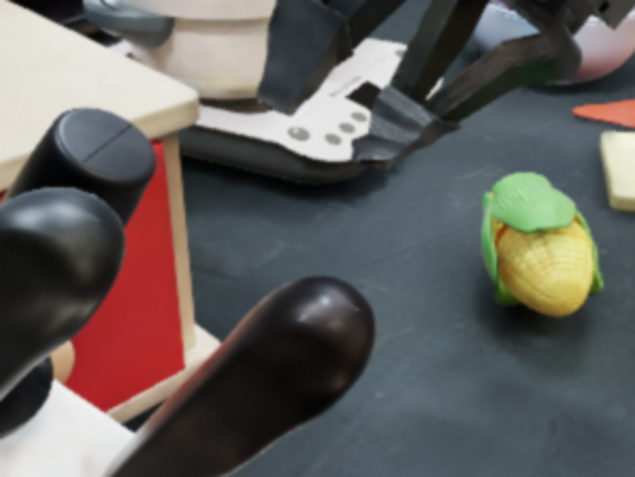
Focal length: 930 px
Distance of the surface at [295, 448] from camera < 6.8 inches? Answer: no
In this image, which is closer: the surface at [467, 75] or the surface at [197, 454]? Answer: Comparing how far the surface at [467, 75] and the surface at [197, 454] are from the camera, the nearer is the surface at [197, 454].
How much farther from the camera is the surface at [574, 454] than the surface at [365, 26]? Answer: Behind the surface at [365, 26], at a greater camera distance, sits the surface at [574, 454], by 2.7 inches.
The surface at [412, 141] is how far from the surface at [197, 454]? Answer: The actual distance between the surface at [197, 454] and the surface at [412, 141] is close to 7.0 inches.
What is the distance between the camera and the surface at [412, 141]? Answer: The photo places the surface at [412, 141] at a depth of 11.8 inches.
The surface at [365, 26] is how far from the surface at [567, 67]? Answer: Measured point to point, the surface at [567, 67] and the surface at [365, 26] are 3.3 inches apart.
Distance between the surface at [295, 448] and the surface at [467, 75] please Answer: The segment joining the surface at [295, 448] and the surface at [467, 75] has a length of 5.4 inches.
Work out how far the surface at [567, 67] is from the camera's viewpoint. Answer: By my estimate, the surface at [567, 67] is 11.5 inches from the camera.
